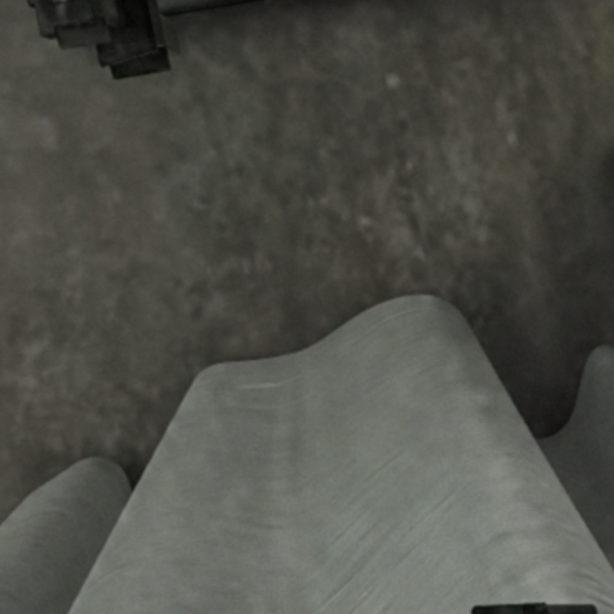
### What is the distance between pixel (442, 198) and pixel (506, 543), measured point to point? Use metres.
0.80 m

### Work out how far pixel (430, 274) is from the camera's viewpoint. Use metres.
1.29 m

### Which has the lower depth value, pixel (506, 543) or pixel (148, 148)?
pixel (506, 543)

